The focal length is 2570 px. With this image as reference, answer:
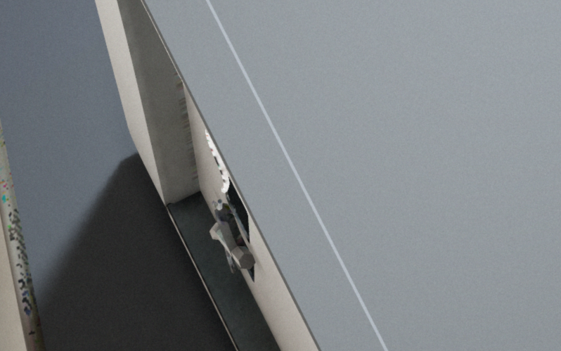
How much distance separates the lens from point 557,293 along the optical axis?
61.0 cm

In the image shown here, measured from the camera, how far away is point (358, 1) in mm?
628

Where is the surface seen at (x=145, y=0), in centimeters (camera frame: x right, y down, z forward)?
(-3.3, -4.3, 62.9)

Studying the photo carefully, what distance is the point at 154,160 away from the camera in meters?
0.900

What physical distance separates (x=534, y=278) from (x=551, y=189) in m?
0.022

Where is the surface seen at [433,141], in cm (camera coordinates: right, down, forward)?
(3.7, -0.8, 61.9)

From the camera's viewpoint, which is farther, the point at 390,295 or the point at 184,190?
the point at 184,190

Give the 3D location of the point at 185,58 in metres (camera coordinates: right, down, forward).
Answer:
(-0.023, -0.029, 0.626)

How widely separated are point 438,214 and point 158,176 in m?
0.317

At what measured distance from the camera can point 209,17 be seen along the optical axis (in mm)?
628

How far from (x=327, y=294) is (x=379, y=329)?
0.049 ft

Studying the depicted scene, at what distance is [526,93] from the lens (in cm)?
62.2

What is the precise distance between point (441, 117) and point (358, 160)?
23mm

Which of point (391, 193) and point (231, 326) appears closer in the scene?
point (391, 193)

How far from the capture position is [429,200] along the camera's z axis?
61.6 cm

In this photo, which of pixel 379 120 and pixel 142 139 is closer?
pixel 379 120

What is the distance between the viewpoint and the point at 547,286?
0.610 m

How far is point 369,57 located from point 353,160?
0.086 feet

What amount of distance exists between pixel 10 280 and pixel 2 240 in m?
0.019

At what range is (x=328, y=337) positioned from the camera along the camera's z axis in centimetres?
60.8

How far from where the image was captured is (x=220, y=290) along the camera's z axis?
0.953 m
